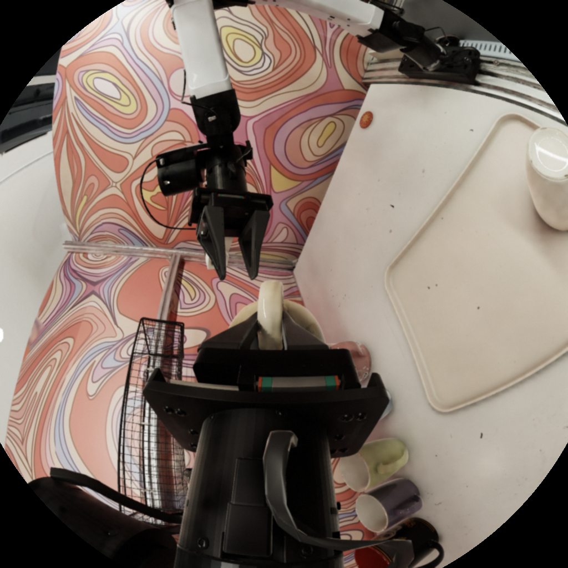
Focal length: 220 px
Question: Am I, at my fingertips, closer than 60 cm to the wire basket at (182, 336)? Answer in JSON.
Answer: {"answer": true}

